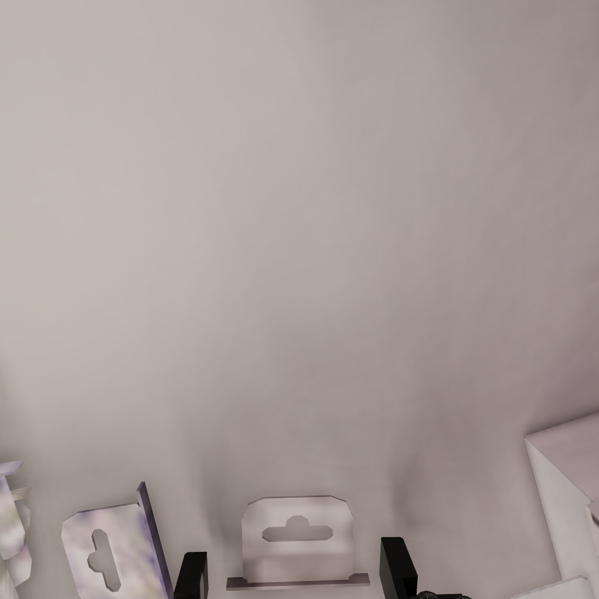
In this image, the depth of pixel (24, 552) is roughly 19.3 cm.
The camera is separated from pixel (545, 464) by 19.1 cm.
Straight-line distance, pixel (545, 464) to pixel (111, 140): 17.7 cm.
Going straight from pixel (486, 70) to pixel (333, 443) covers 13.4 cm.
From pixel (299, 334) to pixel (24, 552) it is 11.8 cm.
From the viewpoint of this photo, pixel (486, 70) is 18.4 cm away.
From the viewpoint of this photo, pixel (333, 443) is 20.4 cm away.
